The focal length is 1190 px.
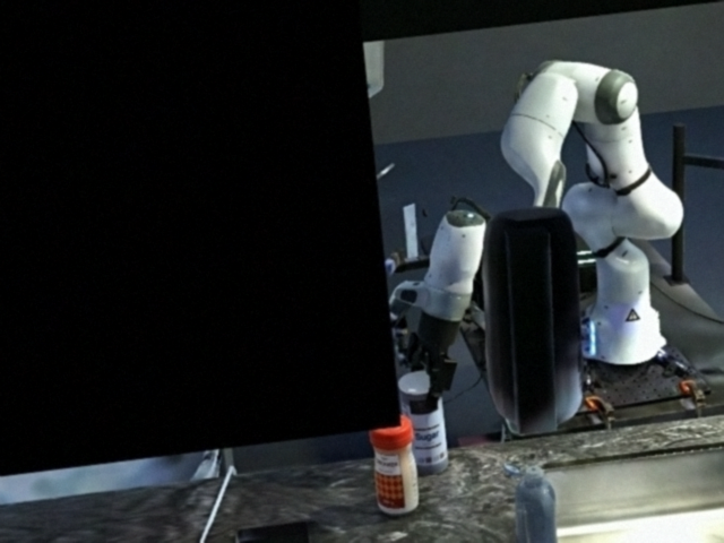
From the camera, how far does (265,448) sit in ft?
12.860

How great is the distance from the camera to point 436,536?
2.028m

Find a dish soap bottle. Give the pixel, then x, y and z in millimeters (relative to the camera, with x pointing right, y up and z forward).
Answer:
(537, 507), at (252, -338, 1705)

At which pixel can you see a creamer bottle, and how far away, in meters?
[394,490], 2.063 meters

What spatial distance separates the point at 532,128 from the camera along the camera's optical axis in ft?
7.073

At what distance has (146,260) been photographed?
138.8 cm

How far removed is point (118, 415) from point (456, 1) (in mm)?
644

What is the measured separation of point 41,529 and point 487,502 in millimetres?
808

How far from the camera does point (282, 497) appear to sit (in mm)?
2181

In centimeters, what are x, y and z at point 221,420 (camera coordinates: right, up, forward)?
(-17.5, -18.5, 147.9)

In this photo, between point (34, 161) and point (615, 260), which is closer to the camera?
point (34, 161)

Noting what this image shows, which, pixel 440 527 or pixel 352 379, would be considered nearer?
pixel 352 379

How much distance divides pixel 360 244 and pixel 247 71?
9.58 inches

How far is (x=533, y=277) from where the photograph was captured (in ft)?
4.743

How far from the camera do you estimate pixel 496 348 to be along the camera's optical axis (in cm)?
152.2

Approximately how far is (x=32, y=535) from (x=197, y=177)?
106.9cm

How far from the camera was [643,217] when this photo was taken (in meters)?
2.421

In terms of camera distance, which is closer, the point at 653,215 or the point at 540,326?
the point at 540,326

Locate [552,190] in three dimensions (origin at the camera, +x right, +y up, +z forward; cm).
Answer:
(34.1, 14.5, 212.7)
